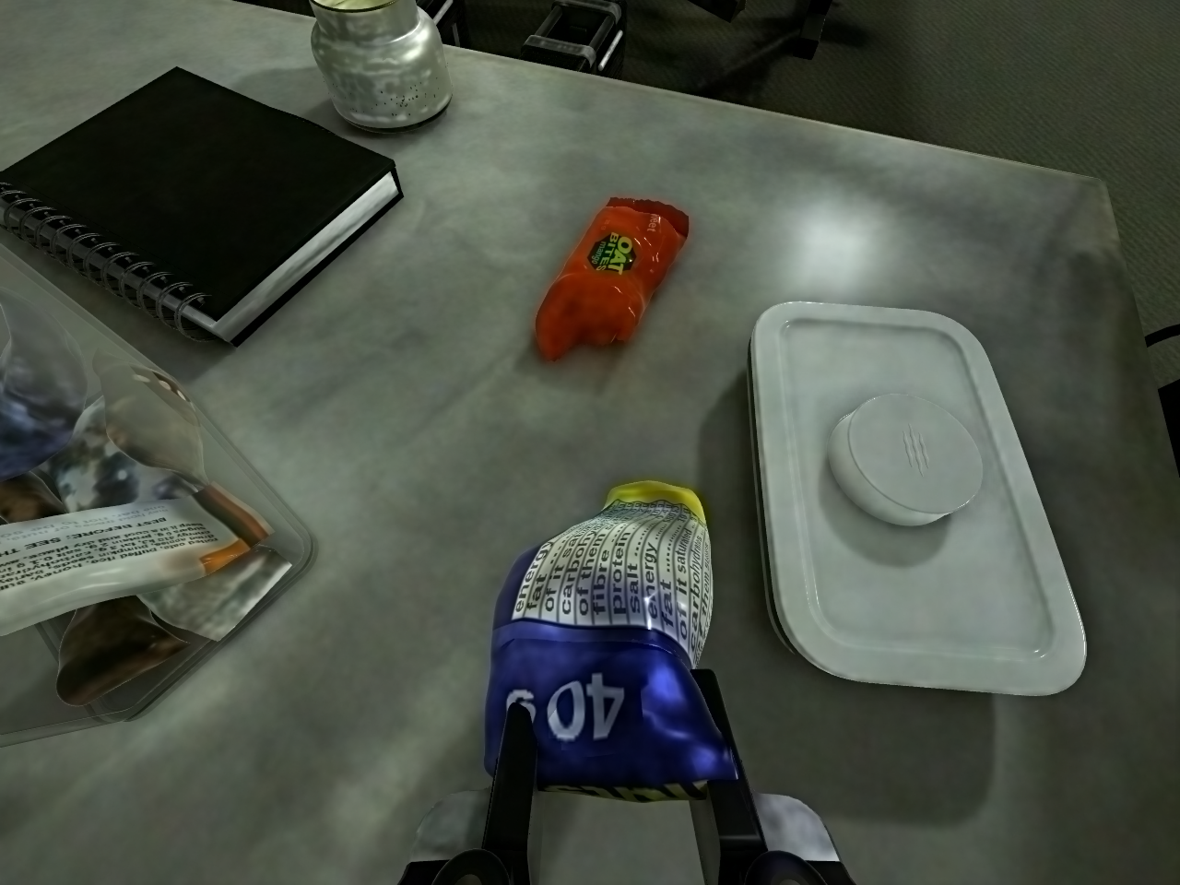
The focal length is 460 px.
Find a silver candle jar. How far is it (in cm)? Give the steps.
Position in the image: (351, 46)
Endpoints: (318, 66), (447, 66)
Apparent span = 447 - 318 = 129 px
Physical span ≈ 7.7 cm
Distance = focal length * physical span / apparent span = 460 * 7.7 / 129 = 27.5 cm
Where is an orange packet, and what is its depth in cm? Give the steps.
Position in the image: (618, 245)
Endpoints: (568, 259), (647, 305)
Apparent span = sqrt((647 - 568)^2 + (305 - 259)^2) = 91 px
Physical span ≈ 4.7 cm
Distance = focal length * physical span / apparent span = 460 * 4.7 / 91 = 23.8 cm
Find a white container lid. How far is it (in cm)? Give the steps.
Position in the image: (865, 415)
Endpoints: (897, 309), (931, 687)
Apparent span = sqrt((931 - 897)^2 + (687 - 309)^2) = 380 px
Physical span ≈ 15.9 cm
Distance = focal length * physical span / apparent span = 460 * 15.9 / 380 = 19.2 cm
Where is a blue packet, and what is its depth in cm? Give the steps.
Position in the image: (592, 653)
Endpoints: (580, 522), (614, 799)
Apparent span = sqrt((614 - 580)^2 + (799 - 522)^2) = 279 px
Physical span ≈ 6.5 cm
Distance = focal length * physical span / apparent span = 460 * 6.5 / 279 = 10.7 cm
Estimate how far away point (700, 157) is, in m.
0.310
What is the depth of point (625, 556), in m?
0.118
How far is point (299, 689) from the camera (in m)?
0.174
